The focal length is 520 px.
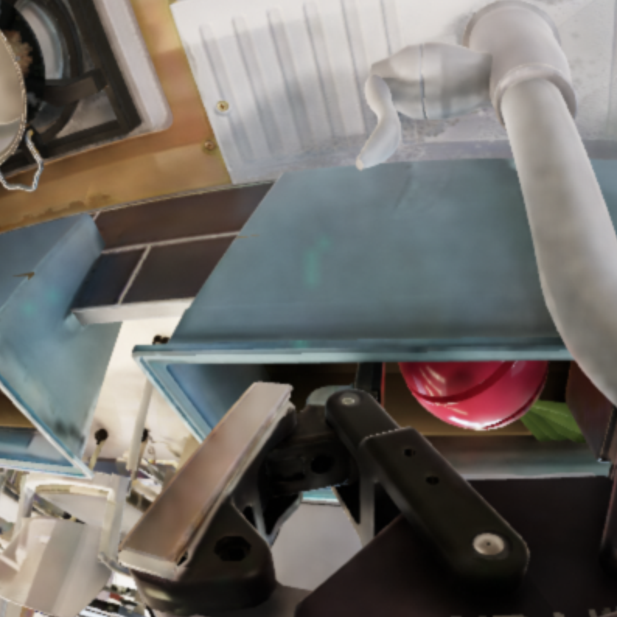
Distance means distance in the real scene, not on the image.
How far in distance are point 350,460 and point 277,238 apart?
0.316 feet

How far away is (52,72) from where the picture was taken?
244 mm

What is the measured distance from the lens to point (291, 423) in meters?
0.113

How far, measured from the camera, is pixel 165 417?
1799 millimetres

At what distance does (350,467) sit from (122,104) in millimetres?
225

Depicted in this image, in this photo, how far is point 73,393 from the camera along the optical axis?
0.251 meters

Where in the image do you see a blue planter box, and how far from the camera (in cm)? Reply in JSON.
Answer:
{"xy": [31, 404], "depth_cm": 21.8}

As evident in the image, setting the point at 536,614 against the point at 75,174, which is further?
the point at 75,174

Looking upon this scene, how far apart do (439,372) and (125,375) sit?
163.2 cm

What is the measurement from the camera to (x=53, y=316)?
0.243m

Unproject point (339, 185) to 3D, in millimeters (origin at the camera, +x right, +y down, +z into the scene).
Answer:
(12, -52, 213)

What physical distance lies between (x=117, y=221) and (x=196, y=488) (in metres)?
0.268

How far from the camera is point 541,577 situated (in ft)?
0.216

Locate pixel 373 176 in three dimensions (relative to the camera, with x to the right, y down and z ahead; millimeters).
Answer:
(27, -56, 213)

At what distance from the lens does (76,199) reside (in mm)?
336

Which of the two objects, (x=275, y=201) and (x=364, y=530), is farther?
(x=275, y=201)

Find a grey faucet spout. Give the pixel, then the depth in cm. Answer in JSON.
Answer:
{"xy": [578, 252], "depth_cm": 9.5}

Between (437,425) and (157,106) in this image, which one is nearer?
(437,425)

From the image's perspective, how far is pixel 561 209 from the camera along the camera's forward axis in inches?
4.17
